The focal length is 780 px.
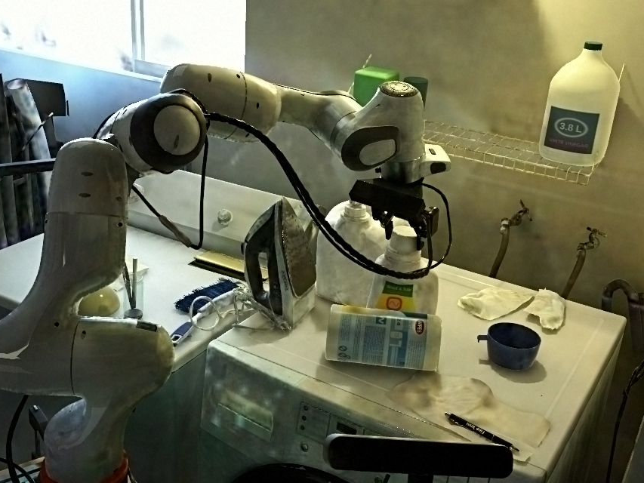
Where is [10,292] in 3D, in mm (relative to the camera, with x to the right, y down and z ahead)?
(-734, 120, 1843)

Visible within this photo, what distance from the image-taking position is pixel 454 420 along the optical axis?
1351 millimetres

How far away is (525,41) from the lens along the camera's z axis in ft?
6.429

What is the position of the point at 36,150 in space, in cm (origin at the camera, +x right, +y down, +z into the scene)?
(-78.9, -25.2, 216.5)

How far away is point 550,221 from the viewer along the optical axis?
2082 millimetres

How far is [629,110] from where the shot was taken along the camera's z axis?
1894 mm

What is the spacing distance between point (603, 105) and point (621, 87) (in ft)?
0.462

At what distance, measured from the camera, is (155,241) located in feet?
7.091

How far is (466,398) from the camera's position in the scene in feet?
4.609

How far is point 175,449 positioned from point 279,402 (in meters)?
0.397

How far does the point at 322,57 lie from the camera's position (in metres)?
2.250

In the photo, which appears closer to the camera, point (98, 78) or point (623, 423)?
point (623, 423)

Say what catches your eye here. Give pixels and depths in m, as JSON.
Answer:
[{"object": "iron", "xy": [274, 229], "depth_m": 1.591}, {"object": "jug", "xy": [584, 116], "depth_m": 1.800}, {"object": "wipes canister", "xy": [395, 330], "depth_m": 1.460}, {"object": "off-white cloth", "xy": [551, 301], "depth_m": 1.746}, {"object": "black pen", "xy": [492, 438], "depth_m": 1.309}]

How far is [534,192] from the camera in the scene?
207.8 cm

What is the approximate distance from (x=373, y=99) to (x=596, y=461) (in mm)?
1448

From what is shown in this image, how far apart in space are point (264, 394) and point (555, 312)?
689mm

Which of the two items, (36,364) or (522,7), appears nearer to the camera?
(36,364)

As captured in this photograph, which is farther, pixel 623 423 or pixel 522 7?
pixel 623 423
